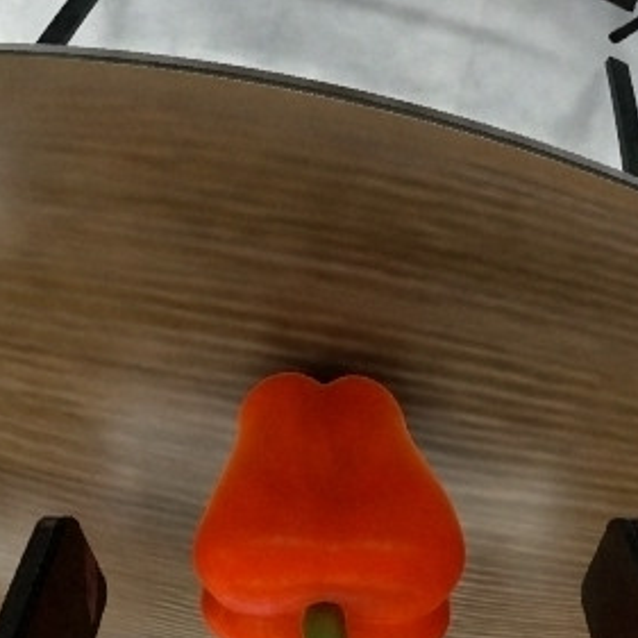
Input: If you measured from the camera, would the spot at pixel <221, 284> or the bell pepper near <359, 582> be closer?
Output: the bell pepper near <359, 582>
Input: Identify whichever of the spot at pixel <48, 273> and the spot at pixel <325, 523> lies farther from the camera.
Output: the spot at pixel <48, 273>
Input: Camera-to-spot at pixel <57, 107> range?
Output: about 4.1 inches
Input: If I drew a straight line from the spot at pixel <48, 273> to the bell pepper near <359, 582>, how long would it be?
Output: about 3.5 inches
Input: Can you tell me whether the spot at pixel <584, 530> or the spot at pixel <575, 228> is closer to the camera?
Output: the spot at pixel <575, 228>
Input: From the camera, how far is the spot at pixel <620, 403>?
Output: about 5.1 inches
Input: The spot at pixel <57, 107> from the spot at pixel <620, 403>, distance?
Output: about 5.4 inches
